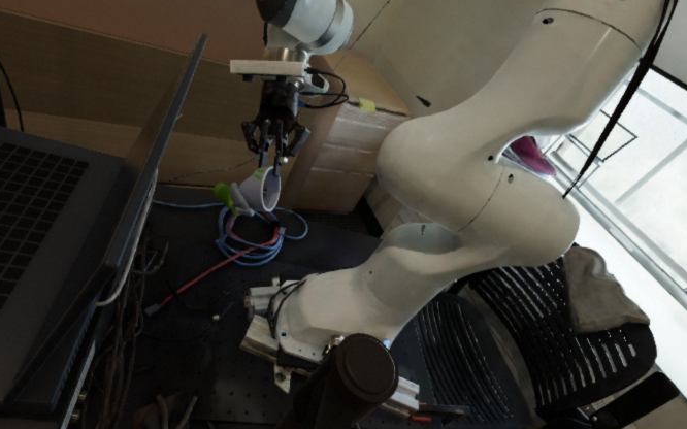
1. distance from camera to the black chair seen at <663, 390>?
approx. 78.8 cm
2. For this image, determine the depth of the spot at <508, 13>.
approx. 147.2 cm
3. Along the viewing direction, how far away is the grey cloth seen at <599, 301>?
approx. 101.8 cm
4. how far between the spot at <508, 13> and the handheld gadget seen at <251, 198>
approx. 135.4 cm
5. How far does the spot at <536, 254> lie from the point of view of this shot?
approx. 43.5 cm
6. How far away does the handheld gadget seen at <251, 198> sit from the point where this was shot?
approx. 66.6 cm
